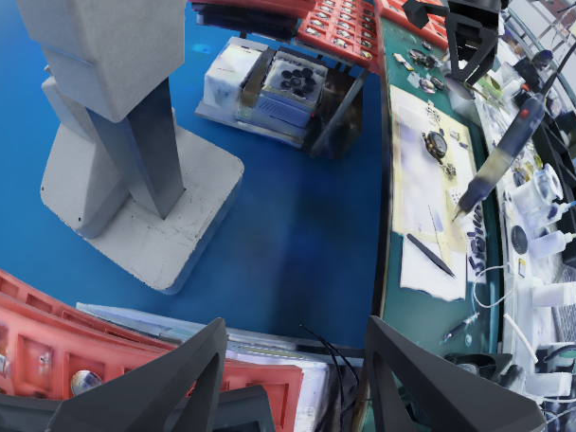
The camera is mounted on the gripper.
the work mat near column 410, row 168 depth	426 mm
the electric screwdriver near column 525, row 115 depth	274 mm
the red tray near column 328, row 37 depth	704 mm
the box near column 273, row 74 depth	1024 mm
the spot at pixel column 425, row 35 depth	649 mm
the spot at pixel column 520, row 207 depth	372 mm
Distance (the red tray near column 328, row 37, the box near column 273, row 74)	369 mm
